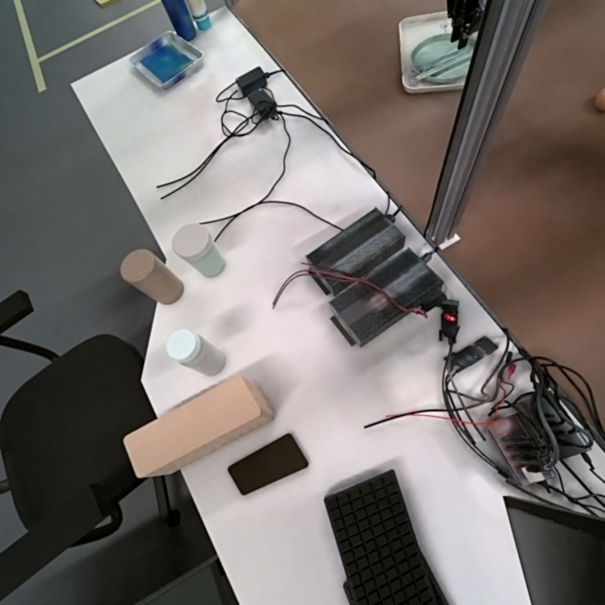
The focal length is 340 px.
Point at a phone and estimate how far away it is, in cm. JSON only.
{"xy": [264, 473], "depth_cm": 60.7}
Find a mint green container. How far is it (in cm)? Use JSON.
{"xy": [208, 263], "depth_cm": 73.8}
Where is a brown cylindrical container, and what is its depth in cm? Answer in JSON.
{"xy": [140, 264], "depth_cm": 68.5}
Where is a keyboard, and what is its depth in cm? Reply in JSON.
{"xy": [399, 569], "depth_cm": 49.7}
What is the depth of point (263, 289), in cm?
76.3
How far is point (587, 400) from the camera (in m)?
0.552
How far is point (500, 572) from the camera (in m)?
0.507
